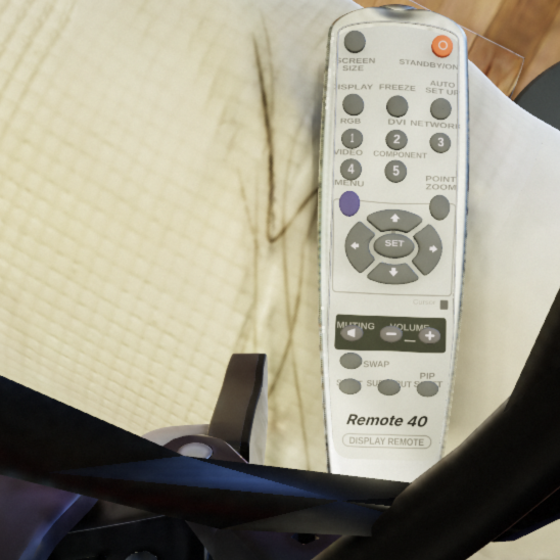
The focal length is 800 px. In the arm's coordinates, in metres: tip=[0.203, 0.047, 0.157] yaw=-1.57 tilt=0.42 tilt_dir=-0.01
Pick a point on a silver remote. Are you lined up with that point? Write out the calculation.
Silver remote: pixel (380, 215)
Going straight down, the gripper lands at: (397, 382)
Gap right in the image ≈ -0.007 m
Gap up in the image ≈ 0.051 m
Image right, in the arm's axes = (cos(yaw), sin(yaw)) = (cos(-1.57), sin(-1.57)) = (0.001, -1.000)
Image up, in the arm's axes = (-sin(yaw), cos(yaw)) = (1.000, 0.001)
Move = gap right × image right + gap up × image up = -0.007 × (0.001, -1.000) + 0.051 × (1.000, 0.001) = (0.051, 0.007) m
Goal = tip + move = (0.203, 0.047) + (0.051, 0.007) = (0.254, 0.054) m
Distance to move = √(0.051² + 0.007²) = 0.051 m
Lined up (within 0.02 m)? 0.051 ≥ 0.02, so no
